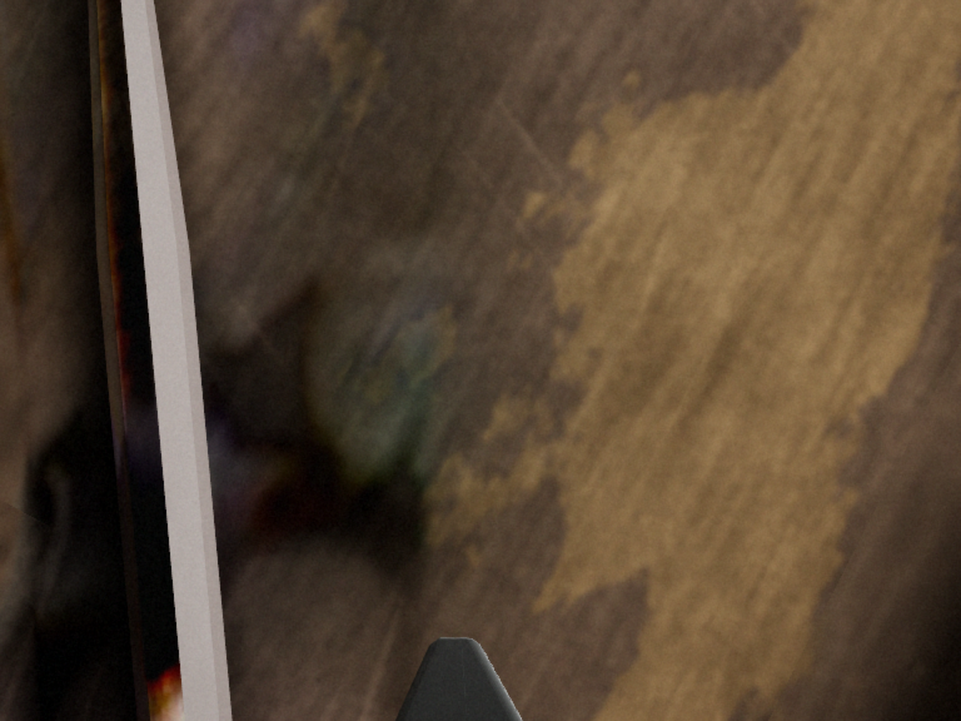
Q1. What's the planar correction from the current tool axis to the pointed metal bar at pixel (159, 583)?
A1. 41 mm to the left, then 17 mm down

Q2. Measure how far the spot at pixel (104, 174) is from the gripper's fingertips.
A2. approximately 90 mm

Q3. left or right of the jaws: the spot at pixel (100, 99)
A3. left

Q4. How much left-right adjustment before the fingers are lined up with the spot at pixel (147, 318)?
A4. 42 mm to the left

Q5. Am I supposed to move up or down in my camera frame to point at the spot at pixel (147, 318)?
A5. up

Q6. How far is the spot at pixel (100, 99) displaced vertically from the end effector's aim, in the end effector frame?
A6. 41 mm up

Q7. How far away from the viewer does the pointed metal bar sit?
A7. approximately 153 mm

